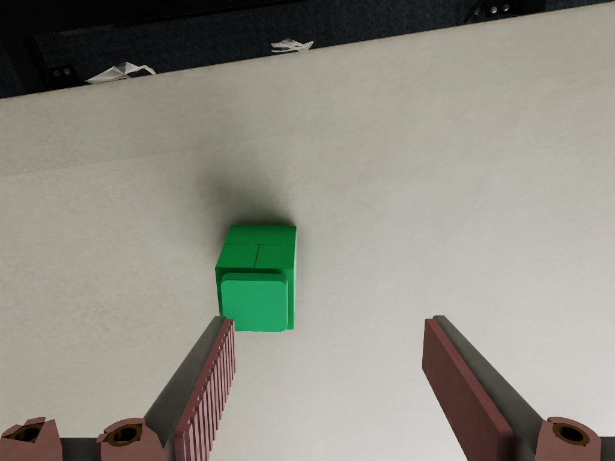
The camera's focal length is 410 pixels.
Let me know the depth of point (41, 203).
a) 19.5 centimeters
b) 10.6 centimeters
a
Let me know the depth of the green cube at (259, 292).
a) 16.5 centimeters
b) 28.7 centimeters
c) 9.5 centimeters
a
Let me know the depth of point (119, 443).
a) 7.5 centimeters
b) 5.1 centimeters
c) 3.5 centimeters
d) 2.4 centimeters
a
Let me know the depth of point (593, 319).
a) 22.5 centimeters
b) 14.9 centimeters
a
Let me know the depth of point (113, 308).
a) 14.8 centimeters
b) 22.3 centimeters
b
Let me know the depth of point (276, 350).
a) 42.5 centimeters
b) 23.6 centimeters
b
